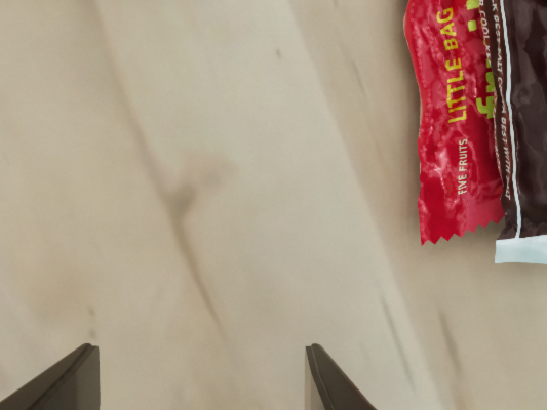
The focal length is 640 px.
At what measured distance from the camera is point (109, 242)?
0.163 meters

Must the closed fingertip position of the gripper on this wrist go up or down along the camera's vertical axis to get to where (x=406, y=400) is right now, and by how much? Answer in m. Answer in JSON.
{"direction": "down", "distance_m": 0.022}

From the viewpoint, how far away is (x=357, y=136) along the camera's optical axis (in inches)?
6.02

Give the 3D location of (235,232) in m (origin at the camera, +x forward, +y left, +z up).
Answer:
(0.161, 0.010, -0.007)

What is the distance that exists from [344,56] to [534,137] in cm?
4.7

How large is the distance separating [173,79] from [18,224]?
55 mm

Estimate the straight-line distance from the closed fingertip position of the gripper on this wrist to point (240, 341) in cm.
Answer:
5.6

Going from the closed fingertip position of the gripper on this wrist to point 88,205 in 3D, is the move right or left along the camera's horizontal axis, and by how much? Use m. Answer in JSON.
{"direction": "left", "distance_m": 0.034}

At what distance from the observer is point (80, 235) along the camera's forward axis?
163mm

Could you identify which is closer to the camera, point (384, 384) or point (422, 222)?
point (422, 222)

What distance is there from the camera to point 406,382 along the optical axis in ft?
0.561

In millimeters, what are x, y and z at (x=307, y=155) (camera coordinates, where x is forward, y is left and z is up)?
(155, -8, 12)

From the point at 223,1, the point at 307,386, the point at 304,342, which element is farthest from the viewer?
the point at 304,342

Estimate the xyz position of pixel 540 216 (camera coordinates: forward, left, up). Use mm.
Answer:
(129, -53, -2)

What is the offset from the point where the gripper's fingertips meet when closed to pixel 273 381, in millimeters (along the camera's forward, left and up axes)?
(59, -13, -17)

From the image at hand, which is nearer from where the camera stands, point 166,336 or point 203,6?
point 203,6

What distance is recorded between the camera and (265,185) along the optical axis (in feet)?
0.515

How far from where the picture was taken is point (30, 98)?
15.3 cm

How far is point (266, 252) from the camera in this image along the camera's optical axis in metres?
0.162

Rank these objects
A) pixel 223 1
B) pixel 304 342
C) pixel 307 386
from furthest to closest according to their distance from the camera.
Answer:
pixel 304 342 > pixel 223 1 > pixel 307 386

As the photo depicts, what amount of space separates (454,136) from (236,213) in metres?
0.055

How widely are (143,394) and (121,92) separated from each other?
82 millimetres

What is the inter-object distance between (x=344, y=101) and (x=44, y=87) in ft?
0.234

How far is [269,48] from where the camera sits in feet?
0.485

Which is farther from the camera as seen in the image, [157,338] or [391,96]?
[157,338]

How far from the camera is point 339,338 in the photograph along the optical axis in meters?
0.168

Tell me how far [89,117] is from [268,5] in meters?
0.050
